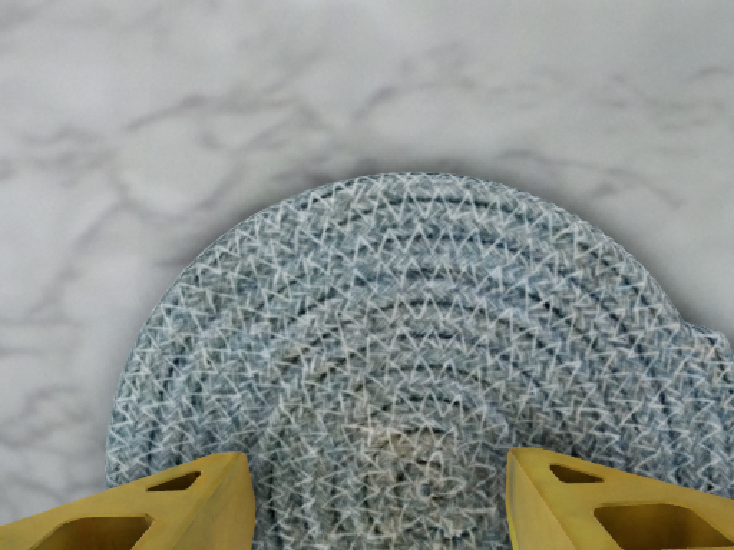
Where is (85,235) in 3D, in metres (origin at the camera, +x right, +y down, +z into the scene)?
(-0.049, -0.007, 0.103)

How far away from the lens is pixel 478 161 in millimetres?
100

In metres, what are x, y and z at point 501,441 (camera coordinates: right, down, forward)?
(0.022, 0.027, 0.096)

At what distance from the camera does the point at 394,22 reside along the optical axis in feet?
0.324

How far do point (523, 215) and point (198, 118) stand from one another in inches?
2.21

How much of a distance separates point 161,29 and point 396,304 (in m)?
0.060

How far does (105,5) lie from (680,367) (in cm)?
11.1

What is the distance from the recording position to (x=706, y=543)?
0.211ft

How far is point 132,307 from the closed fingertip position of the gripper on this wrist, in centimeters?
5.0

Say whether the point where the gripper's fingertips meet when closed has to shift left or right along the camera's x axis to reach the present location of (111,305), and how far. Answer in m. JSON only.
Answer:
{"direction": "left", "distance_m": 0.046}

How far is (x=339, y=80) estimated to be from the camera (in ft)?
0.328

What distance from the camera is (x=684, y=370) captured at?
0.094 m

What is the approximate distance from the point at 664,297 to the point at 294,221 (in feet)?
0.194

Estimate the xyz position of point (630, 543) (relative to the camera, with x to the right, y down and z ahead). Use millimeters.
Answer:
(31, 32, 72)

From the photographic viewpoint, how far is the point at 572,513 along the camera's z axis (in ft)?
0.220

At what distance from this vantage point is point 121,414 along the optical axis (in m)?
0.098

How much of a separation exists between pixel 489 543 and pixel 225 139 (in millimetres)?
80

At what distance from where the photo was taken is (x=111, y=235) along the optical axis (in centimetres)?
10.3

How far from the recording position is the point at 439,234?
0.094 metres

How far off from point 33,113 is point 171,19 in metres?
0.029

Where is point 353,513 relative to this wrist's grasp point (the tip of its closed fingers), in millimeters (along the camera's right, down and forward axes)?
(-4, 9, 1)
